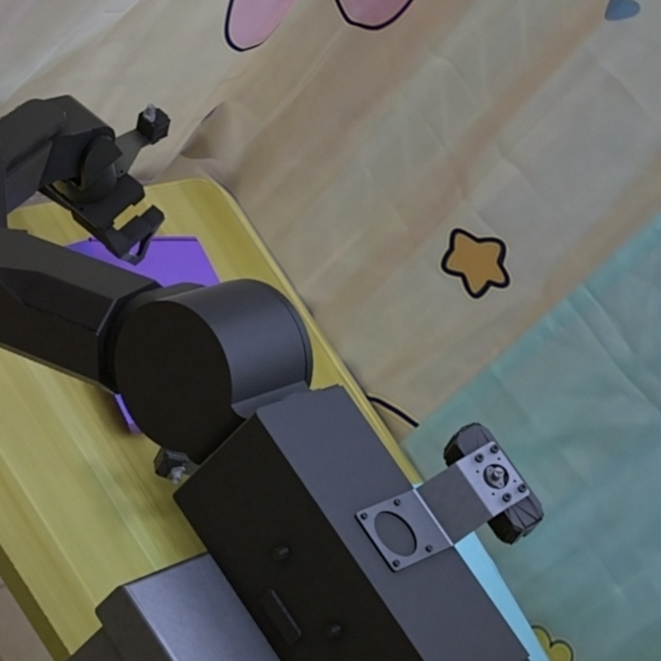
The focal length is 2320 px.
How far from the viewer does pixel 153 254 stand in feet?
8.214

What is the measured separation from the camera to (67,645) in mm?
2159

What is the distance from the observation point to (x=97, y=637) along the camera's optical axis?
1.738 metres

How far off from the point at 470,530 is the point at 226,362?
225 millimetres

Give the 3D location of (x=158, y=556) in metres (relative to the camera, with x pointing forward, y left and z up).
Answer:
(2.303, 0.171, -0.224)

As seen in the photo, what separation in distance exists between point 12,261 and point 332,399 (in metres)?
0.300

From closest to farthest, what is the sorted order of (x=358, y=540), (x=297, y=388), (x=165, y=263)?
(x=358, y=540) < (x=297, y=388) < (x=165, y=263)

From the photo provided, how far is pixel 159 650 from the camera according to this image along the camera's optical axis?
168.6cm

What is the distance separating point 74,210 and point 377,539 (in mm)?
746

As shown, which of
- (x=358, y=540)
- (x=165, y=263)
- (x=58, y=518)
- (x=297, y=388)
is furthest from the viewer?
(x=165, y=263)

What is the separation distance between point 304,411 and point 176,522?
62.4 centimetres

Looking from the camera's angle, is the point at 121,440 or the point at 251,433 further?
the point at 121,440

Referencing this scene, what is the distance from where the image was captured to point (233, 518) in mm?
1751

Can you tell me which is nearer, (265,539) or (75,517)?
(265,539)

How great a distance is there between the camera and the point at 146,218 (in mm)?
2355

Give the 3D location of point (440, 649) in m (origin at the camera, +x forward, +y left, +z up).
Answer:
(1.684, -0.080, -0.231)

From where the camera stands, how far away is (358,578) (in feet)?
5.540

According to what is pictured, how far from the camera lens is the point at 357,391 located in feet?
8.731

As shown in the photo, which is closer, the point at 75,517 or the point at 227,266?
the point at 75,517

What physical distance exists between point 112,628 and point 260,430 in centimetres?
18.3

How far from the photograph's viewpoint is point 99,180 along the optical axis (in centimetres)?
230.9

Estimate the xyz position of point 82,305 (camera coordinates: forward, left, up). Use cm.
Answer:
(183.6, 19.6, 2.0)

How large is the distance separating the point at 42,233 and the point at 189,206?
0.793ft
